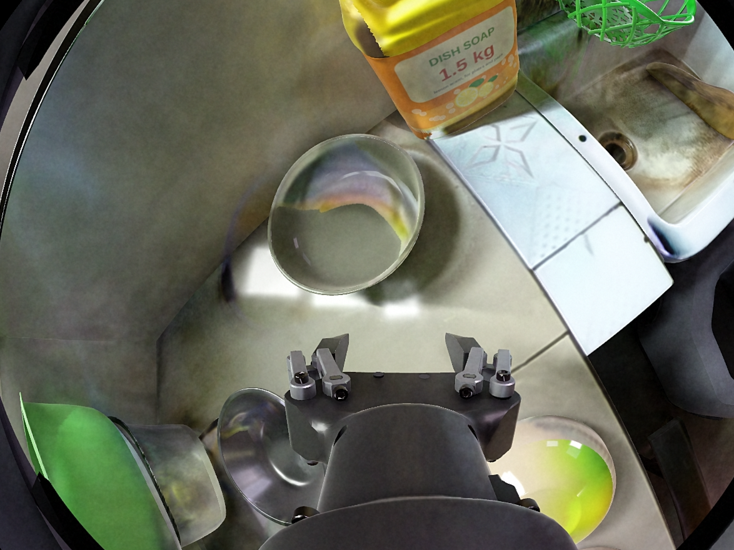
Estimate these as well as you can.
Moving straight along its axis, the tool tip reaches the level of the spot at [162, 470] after 3.8 centimeters.
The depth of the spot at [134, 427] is 32.9 centimeters.
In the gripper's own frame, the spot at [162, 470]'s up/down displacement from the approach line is 21.2 centimeters down.
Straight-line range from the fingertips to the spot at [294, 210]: 21.2 centimeters.
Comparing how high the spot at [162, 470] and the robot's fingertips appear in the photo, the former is lower.
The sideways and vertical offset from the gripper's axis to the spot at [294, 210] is 11.6 centimeters to the left and 10.4 centimeters up.
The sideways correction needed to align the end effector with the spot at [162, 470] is 30.4 centimeters to the left.
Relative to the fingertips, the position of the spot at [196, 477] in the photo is lower.
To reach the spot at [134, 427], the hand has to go left.
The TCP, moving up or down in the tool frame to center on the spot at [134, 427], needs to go 17.7 centimeters down.
